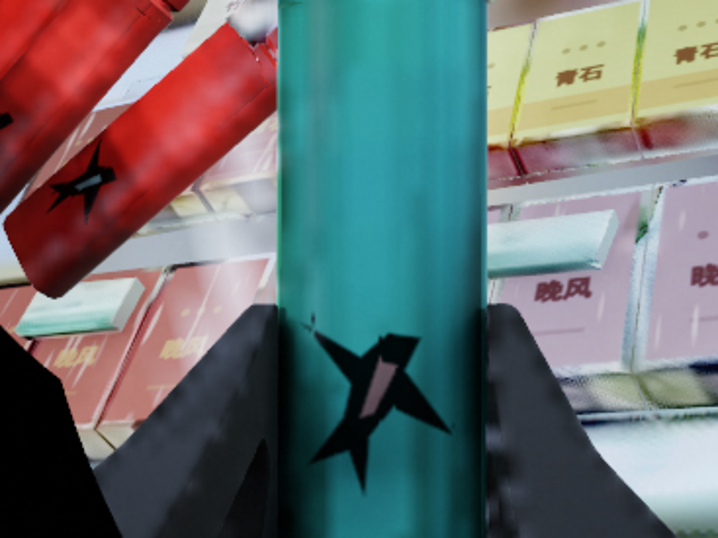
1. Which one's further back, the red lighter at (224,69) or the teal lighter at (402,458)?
The red lighter
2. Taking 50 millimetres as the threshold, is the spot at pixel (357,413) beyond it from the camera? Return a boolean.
True
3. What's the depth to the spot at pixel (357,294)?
126 millimetres
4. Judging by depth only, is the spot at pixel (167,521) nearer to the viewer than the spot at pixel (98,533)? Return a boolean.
False
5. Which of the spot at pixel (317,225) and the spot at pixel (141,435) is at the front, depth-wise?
The spot at pixel (141,435)
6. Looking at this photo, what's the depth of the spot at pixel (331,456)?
125 millimetres
